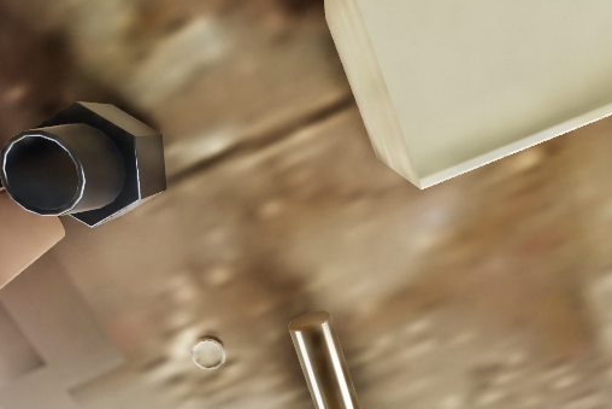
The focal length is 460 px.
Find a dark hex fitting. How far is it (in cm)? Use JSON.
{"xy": [110, 171], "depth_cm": 8.6}
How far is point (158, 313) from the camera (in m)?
0.119
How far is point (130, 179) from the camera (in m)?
0.092
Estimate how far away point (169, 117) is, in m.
0.104
